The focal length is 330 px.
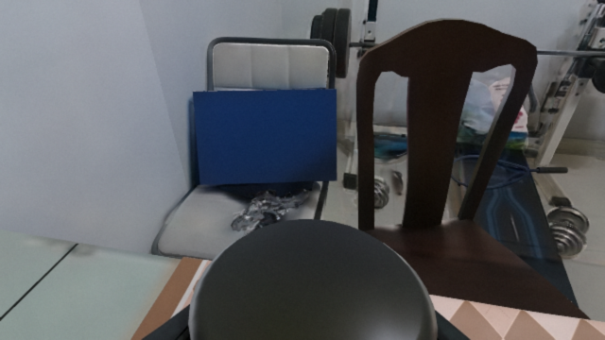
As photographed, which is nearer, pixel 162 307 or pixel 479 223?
pixel 162 307

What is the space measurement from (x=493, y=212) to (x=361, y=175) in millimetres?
862

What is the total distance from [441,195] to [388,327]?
92.7cm

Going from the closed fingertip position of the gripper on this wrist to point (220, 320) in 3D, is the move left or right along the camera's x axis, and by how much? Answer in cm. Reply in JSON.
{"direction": "left", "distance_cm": 1.8}

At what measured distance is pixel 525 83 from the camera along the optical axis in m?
0.798

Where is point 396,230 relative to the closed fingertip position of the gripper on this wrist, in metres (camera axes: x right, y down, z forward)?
(0.266, 0.133, 0.847)

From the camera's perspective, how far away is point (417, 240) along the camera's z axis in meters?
0.911

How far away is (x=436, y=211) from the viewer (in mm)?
931

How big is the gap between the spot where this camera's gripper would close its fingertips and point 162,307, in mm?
364

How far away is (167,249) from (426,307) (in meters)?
0.906

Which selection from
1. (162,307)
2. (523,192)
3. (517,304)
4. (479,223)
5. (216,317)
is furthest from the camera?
(523,192)

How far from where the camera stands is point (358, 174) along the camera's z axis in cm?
87.3

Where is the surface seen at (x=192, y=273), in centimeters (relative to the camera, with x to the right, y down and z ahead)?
(-14.4, 13.5, 43.4)

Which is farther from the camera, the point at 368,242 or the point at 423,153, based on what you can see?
the point at 423,153

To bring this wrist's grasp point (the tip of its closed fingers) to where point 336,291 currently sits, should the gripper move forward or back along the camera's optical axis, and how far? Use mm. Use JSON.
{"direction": "back", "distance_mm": 28}

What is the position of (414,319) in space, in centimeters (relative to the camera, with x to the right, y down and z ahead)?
(2.1, 2.8, 6.3)

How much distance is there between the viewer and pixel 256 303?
0.066 metres

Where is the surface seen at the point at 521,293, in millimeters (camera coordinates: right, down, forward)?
(508, 286, 769)

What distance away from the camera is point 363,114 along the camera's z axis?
30.74 inches

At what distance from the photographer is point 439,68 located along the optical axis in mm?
792

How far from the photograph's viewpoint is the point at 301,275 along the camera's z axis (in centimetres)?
7.2

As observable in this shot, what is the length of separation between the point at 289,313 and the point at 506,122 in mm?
961

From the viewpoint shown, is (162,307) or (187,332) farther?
(162,307)

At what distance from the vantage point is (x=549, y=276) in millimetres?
1203

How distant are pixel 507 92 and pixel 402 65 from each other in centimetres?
28.7

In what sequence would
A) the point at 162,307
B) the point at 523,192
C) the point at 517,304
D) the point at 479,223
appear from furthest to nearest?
the point at 523,192, the point at 479,223, the point at 517,304, the point at 162,307
